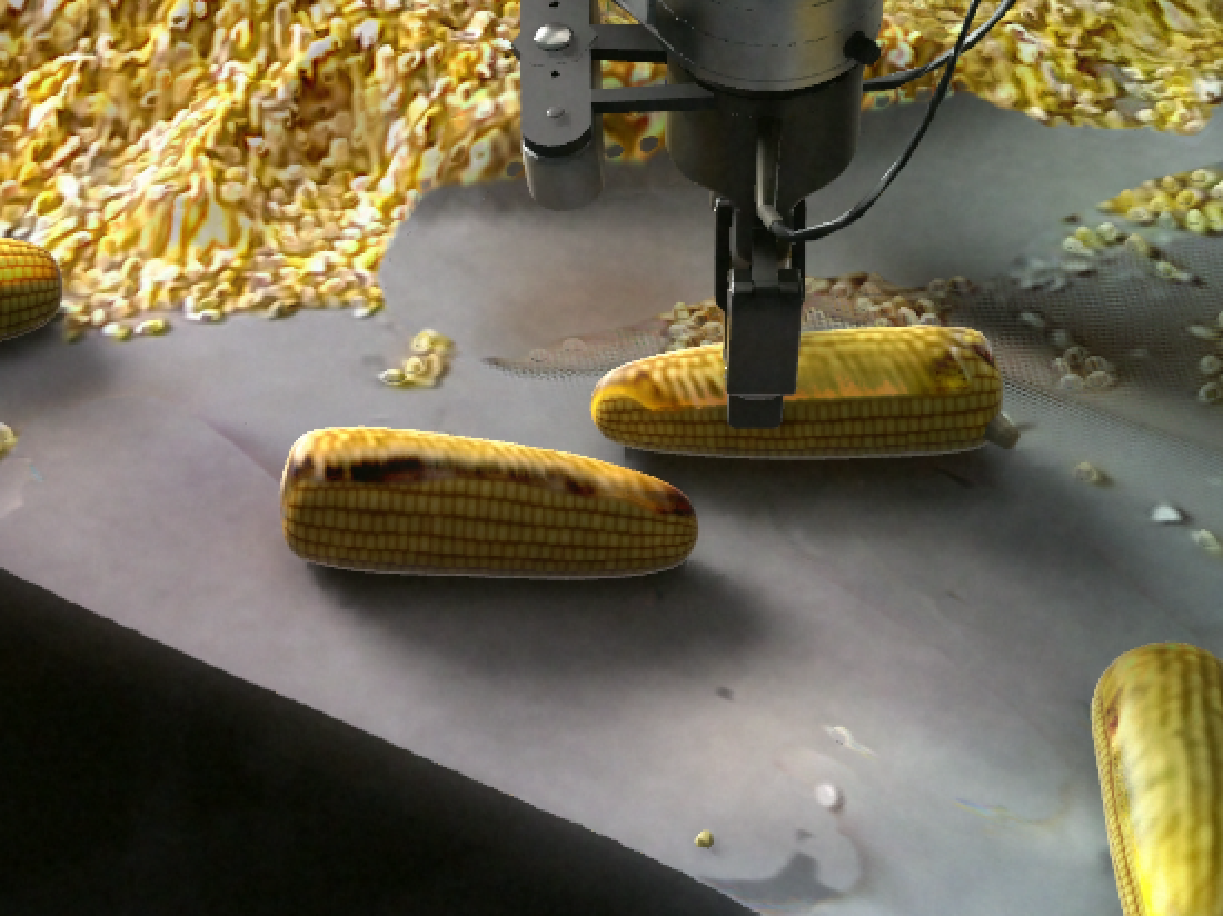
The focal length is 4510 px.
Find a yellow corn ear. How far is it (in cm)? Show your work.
Location: (496, 510)
Endpoints: (280, 495), (695, 513)
Apparent size = √((695 − 280)² + (513 − 495)²) = 415 px
Actual size ≈ 16.3 cm
Distance from the camera = focal length × actual size / apparent size = 4510 × 16.3 / 415 = 177.1 cm
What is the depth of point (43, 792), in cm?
168.6
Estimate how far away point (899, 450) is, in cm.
182.9
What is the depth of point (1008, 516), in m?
1.82
